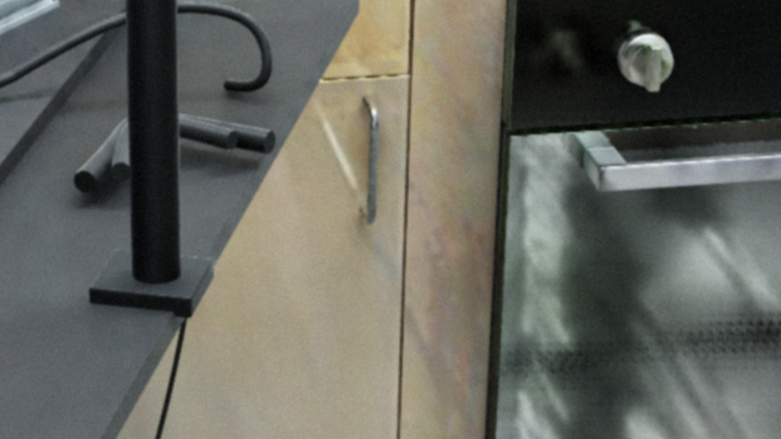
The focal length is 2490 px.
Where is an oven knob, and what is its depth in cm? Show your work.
Pixel: (636, 57)
Endpoints: (623, 44), (669, 74)
Size in the image = √((669 − 623)² + (74 − 44)²) = 55 px
True size ≈ 4.6 cm
Depth = focal length × true size / size in the image = 2490 × 4.6 / 55 = 208.3 cm
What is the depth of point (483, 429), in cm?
226.6
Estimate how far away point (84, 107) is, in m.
1.54
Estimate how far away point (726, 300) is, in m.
2.22
